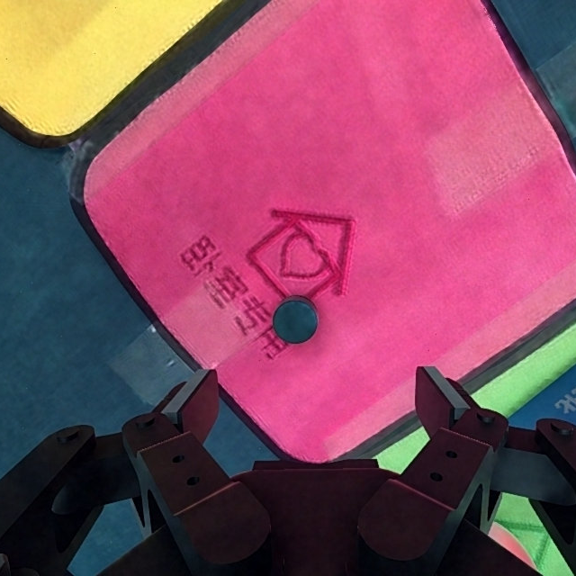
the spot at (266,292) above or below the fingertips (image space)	above
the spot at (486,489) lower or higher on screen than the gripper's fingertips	lower
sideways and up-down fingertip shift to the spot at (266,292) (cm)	left by 4 and up by 2
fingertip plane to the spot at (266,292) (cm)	10
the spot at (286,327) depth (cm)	23
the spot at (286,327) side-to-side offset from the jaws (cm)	left by 2
